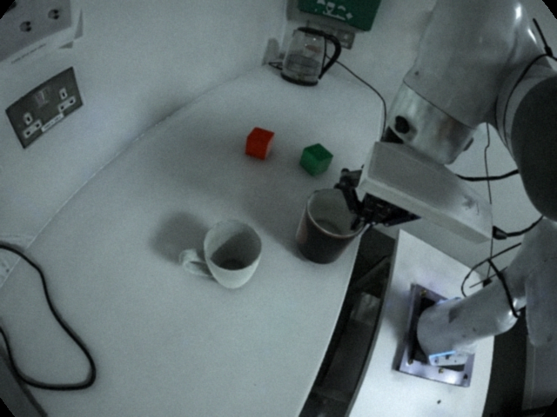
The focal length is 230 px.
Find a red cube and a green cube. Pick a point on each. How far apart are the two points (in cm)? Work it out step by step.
Red cube: at (261, 147), depth ~ 49.3 cm
Green cube: at (322, 160), depth ~ 48.1 cm
Gap across the image ~ 13.4 cm
Depth gap = 49.3 - 48.1 = 1.2 cm
Distance = sqrt(gap across the image**2 + depth gap**2) = sqrt(13.4**2 + 1.2**2) = 13.5 cm
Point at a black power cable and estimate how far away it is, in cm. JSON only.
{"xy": [50, 302], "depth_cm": 22.0}
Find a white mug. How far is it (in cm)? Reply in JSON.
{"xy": [231, 259], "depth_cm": 35.3}
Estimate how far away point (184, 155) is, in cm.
48.8
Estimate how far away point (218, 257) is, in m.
0.331
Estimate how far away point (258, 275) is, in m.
0.355
